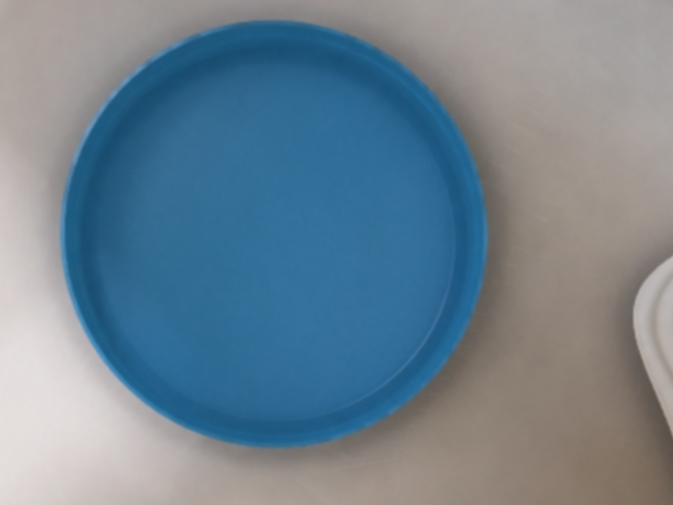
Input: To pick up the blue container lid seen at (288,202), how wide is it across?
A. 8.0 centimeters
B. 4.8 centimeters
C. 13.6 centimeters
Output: C. 13.6 centimeters
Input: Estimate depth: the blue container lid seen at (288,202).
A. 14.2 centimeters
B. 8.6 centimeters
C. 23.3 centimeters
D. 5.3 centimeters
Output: C. 23.3 centimeters
